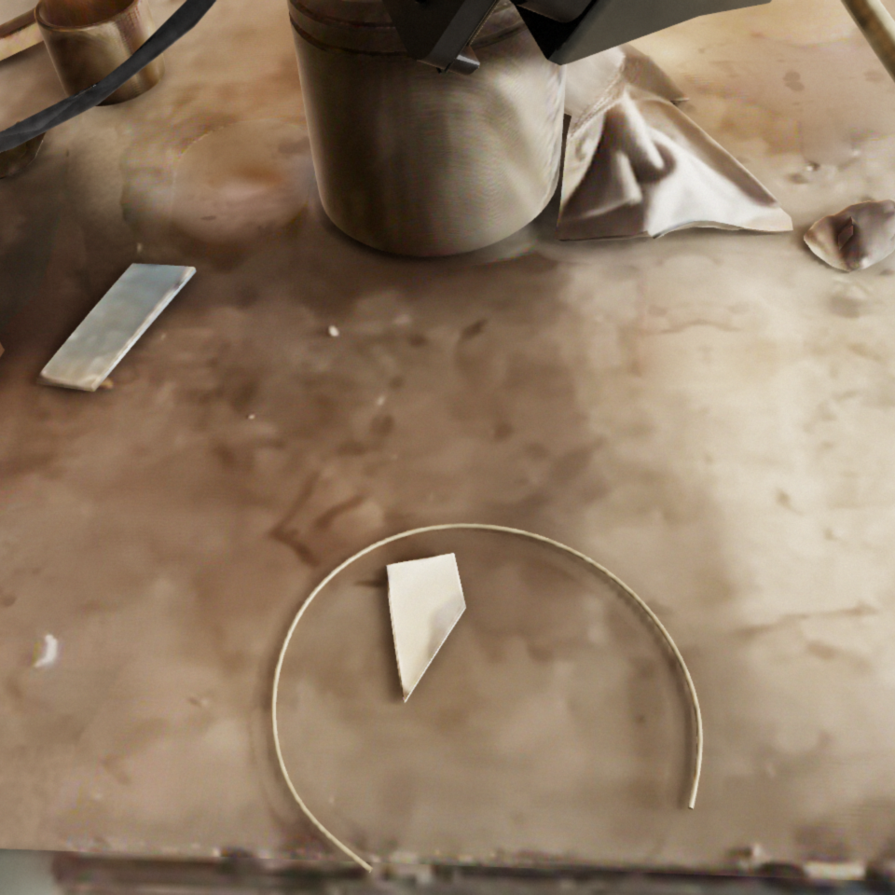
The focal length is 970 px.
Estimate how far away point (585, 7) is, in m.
0.196
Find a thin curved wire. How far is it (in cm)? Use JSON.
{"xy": [698, 761], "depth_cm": 27.9}
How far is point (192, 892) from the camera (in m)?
0.282
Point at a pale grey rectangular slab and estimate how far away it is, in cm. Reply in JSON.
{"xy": [95, 337], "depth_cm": 41.4}
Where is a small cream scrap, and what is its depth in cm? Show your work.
Pixel: (434, 612)
Endpoints: (392, 632), (455, 624)
Size in the image = √((455 − 392)² + (632 − 624)²) = 64 px
Physical size ≈ 2.1 cm
Depth = focal length × physical size ÷ size in the image = 970 × 2.1 ÷ 64 = 31.8 cm
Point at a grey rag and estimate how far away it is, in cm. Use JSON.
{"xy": [654, 184], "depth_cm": 40.3}
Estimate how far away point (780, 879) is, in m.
0.266
